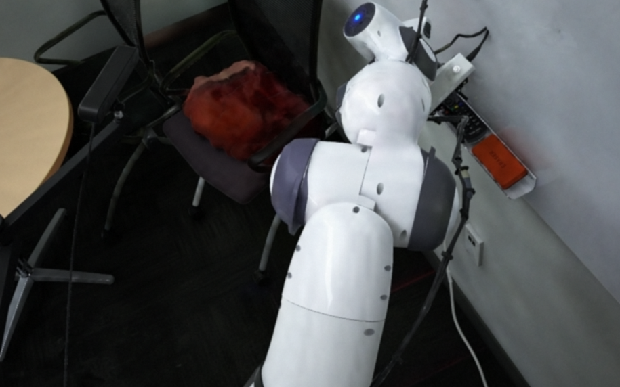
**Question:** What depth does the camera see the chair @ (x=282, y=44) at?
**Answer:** 1.99 m

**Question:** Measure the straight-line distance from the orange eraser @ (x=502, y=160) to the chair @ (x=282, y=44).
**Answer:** 0.96 m

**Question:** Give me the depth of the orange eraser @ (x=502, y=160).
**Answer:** 1.24 m

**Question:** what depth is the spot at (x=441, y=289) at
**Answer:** 2.16 m

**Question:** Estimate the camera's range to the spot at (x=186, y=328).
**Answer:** 2.24 m

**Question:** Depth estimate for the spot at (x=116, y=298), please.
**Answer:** 2.36 m

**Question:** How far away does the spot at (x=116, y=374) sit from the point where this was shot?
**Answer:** 2.17 m

